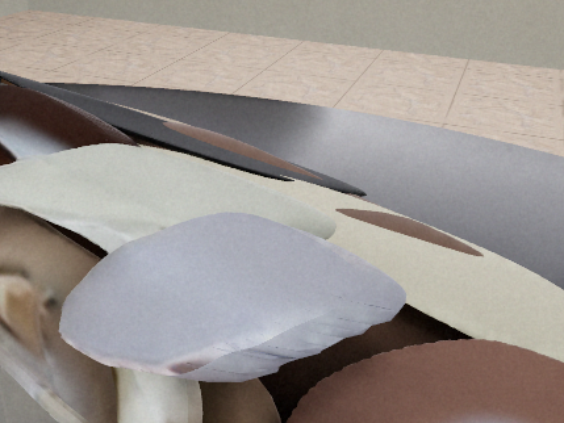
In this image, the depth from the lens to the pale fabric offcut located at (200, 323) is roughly 11 centimetres.
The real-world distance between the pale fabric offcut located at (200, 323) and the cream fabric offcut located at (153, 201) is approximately 5 centimetres.
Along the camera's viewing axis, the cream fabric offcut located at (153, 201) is 16 centimetres out.
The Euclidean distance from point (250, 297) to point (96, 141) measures 9 centimetres.
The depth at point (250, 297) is 12 centimetres.
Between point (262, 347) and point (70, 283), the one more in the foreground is point (262, 347).
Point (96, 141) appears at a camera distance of 19 centimetres.
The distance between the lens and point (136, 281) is 13 centimetres.
